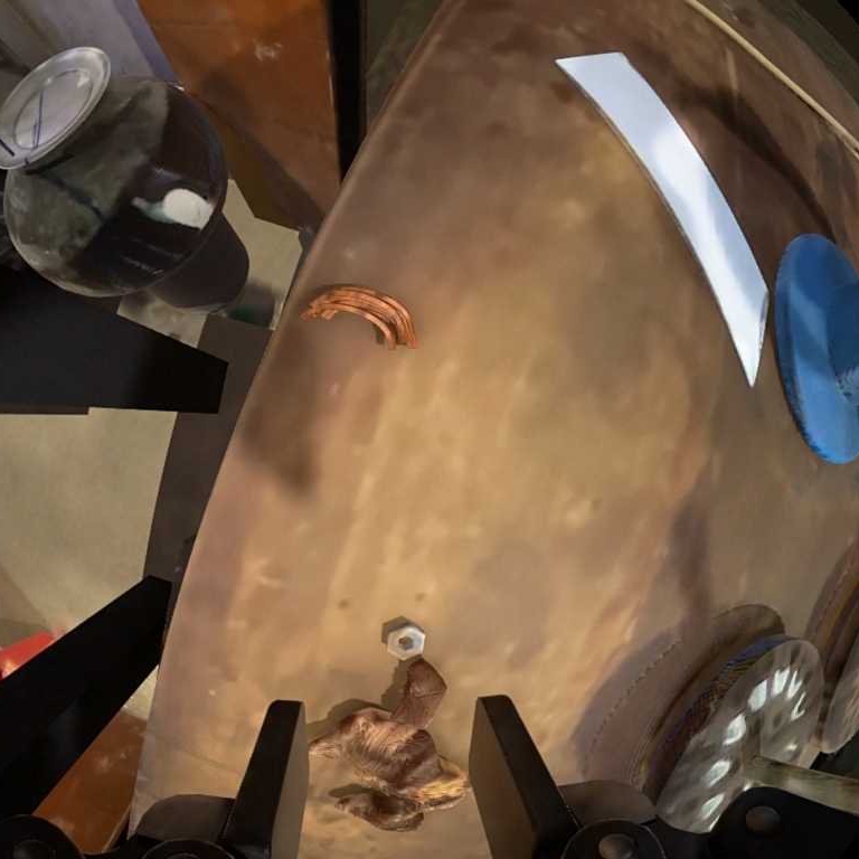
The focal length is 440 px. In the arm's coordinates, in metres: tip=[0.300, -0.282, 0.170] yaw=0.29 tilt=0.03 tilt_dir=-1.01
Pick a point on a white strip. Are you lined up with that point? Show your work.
White strip: at (592, 75)
Going straight down, the gripper lands at: (379, 589)
Gap right in the picture ≈ 0.107 m
Gap up in the picture ≈ 0.236 m
Picture right, in the arm's axes = (cos(yaw), sin(yaw)) = (cos(0.29), sin(0.29)) = (0.958, 0.286)
Picture up, in the arm's axes = (-sin(yaw), cos(yaw)) = (-0.286, 0.958)
Move = gap right * picture right + gap up * picture up = 0.107 * (0.958, 0.286) + 0.236 * (-0.286, 0.958) = (0.035, 0.257) m
New position = tip + move = (0.300, -0.282) + (0.035, 0.257) = (0.335, -0.025) m
Distance to move = sqrt(0.035^2 + 0.257^2) = 0.259 m
Lined up (within 0.02 m)? 0.259 >= 0.02, so no
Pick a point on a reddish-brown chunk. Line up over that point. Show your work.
Reddish-brown chunk: at (419, 687)
Going straight down, the gripper lands at: (379, 589)
Gap right in the picture ≈ 0.016 m
Gap up in the picture ≈ -0.037 m
Picture right, in the arm's axes = (cos(yaw), sin(yaw)) = (cos(0.29), sin(0.29)) = (0.958, 0.286)
Picture up, in the arm's axes = (-sin(yaw), cos(yaw)) = (-0.286, 0.958)
Move = gap right * picture right + gap up * picture up = 0.016 * (0.958, 0.286) + (-0.037) * (-0.286, 0.958) = (0.026, -0.031) m
New position = tip + move = (0.300, -0.282) + (0.026, -0.031) = (0.326, -0.313) m
Distance to move = sqrt(0.026^2 + (-0.031)^2) = 0.040 m
Lined up before moving (within 0.02 m)? 0.040 >= 0.02, so no
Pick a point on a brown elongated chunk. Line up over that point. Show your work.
Brown elongated chunk: at (366, 810)
Going straight down, the gripper lands at: (379, 589)
Gap right in the picture ≈ -0.004 m
Gap up in the picture ≈ -0.109 m
Picture right, in the arm's axes = (cos(yaw), sin(yaw)) = (cos(0.29), sin(0.29)) = (0.958, 0.286)
Picture up, in the arm's axes = (-sin(yaw), cos(yaw)) = (-0.286, 0.958)
Move = gap right * picture right + gap up * picture up = -0.004 * (0.958, 0.286) + (-0.109) * (-0.286, 0.958) = (0.027, -0.106) m
New position = tip + move = (0.300, -0.282) + (0.027, -0.106) = (0.327, -0.388) m
Distance to move = sqrt(0.027^2 + (-0.106)^2) = 0.109 m
Lined up before moving (within 0.02 m)? 0.109 >= 0.02, so no
